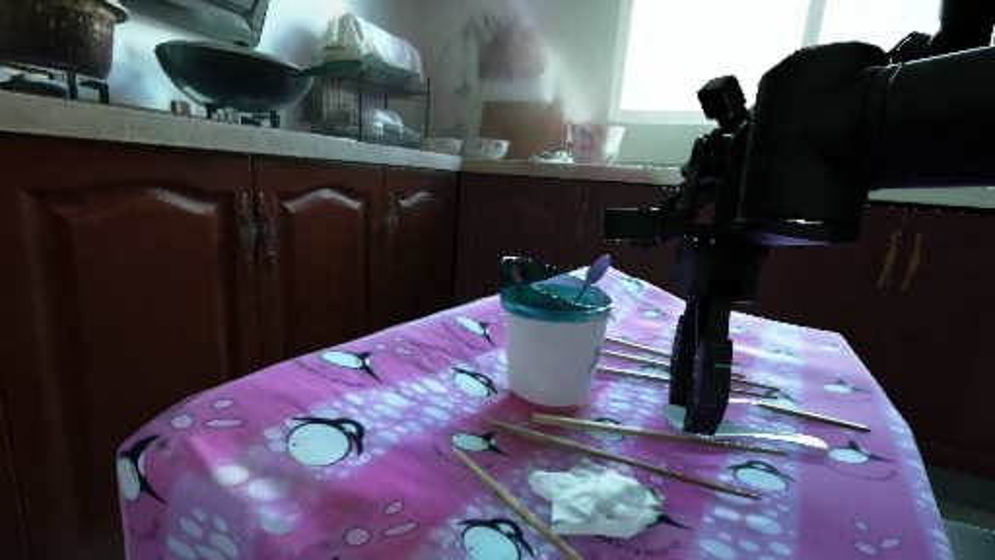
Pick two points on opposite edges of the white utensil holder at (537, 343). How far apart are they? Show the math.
Actual size ~ 10.8 cm
Opposite edges: (505, 325), (602, 349)
Size in the image = sqrt((602 - 505)**2 + (349 - 325)**2) = 100 px
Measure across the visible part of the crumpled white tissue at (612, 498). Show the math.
Actual size ~ 9.4 cm
Opposite edges: (540, 495), (662, 501)
Size in the image = sqrt((662 - 540)**2 + (501 - 495)**2) = 122 px
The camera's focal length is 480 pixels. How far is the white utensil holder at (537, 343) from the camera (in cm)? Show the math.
Distance = focal length * actual size / size in the image = 480 * 10.8 / 100 = 51.8 cm
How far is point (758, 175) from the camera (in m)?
0.327
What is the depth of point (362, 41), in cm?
172.3
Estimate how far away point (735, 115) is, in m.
0.645
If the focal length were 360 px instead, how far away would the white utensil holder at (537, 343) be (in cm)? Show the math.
Distance = focal length * actual size / size in the image = 360 * 10.8 / 100 = 38.9 cm
